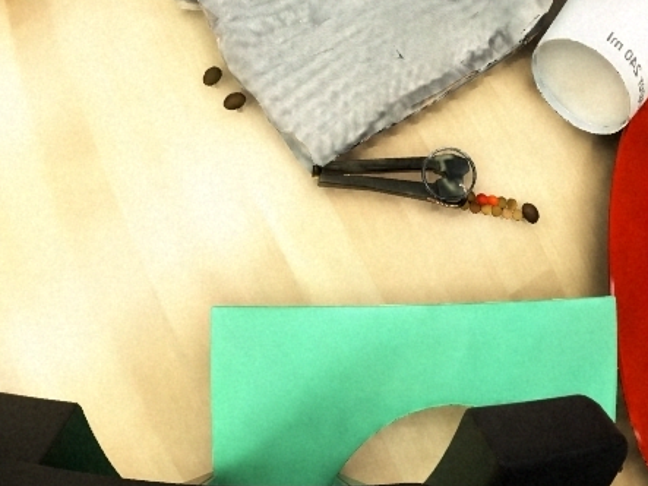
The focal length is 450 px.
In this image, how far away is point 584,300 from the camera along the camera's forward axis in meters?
0.150

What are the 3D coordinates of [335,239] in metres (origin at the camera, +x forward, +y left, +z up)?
(0.182, -0.005, 0.001)

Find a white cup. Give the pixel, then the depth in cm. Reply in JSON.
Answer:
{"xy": [581, 78], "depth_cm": 17.9}

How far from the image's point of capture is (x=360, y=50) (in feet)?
0.591

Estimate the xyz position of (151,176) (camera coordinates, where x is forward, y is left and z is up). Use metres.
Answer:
(0.179, 0.072, 0.028)

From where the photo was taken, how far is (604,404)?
14.4cm

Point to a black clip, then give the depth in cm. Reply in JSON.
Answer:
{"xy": [454, 183], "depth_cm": 18.4}

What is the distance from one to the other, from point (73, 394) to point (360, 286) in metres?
0.126

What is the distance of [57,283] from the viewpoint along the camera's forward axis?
16.7 centimetres

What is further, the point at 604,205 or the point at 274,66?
the point at 604,205

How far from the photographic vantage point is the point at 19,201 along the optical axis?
171 mm

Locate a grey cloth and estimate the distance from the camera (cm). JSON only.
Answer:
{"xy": [448, 2], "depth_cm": 19.1}

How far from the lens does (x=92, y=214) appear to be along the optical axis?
17.4cm

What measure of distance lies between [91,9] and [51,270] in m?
0.136

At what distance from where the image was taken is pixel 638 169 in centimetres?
18.2

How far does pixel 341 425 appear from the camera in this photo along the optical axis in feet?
0.440

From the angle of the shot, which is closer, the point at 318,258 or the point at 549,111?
the point at 318,258

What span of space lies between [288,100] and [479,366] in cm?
12.3

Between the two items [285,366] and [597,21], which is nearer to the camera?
[285,366]

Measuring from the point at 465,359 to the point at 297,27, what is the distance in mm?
151
